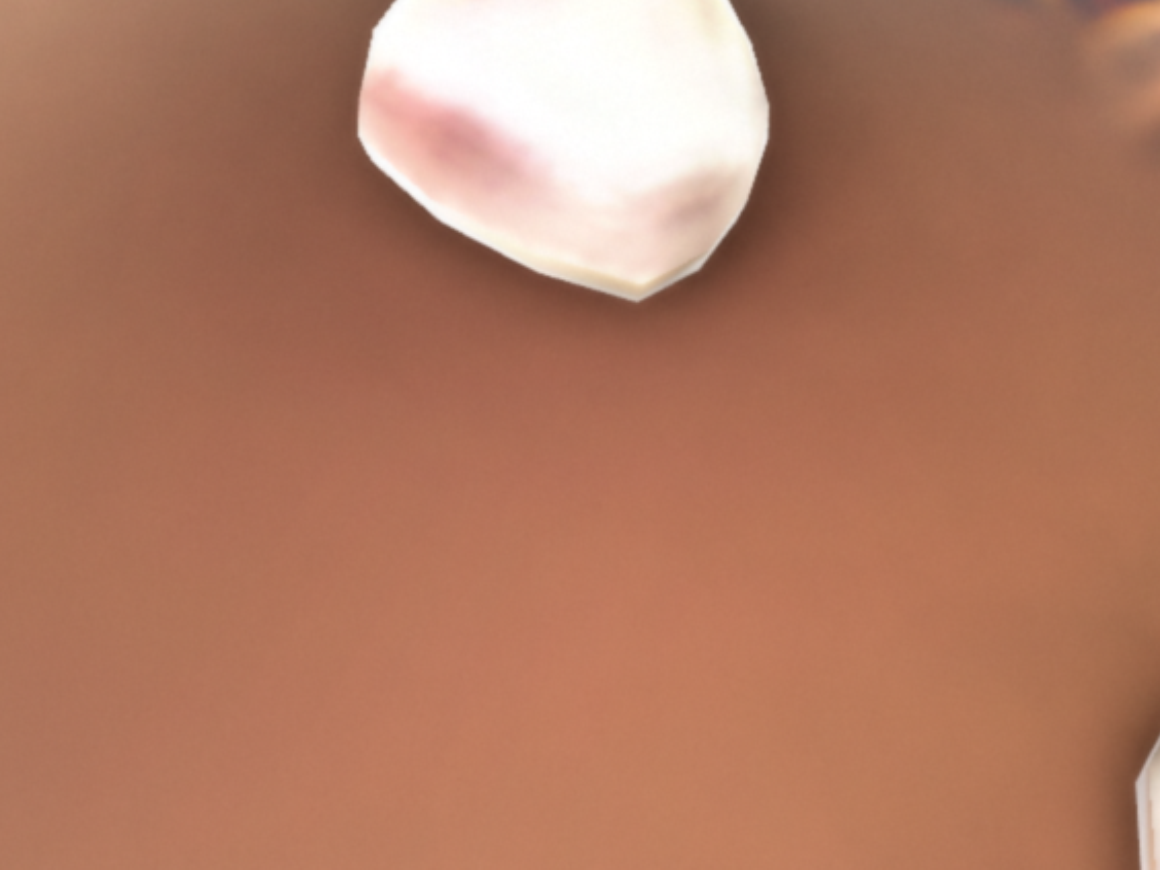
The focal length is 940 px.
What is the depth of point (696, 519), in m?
0.085
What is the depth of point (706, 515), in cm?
8.5
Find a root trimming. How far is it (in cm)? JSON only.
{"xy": [504, 79], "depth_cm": 9.3}
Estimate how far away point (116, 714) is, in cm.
7.0
